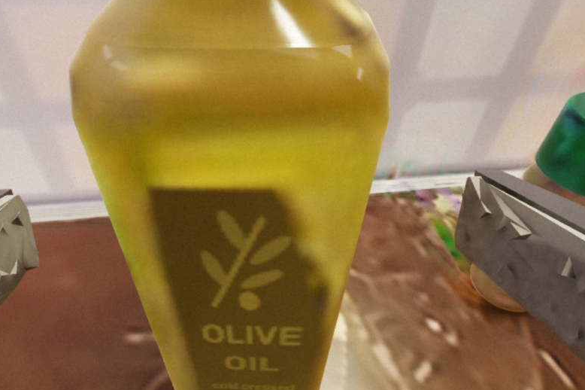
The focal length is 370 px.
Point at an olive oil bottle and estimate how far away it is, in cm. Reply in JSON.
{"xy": [191, 148], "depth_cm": 4.5}
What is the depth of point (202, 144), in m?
0.04
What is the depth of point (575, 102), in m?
0.13
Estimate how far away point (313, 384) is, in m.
0.09
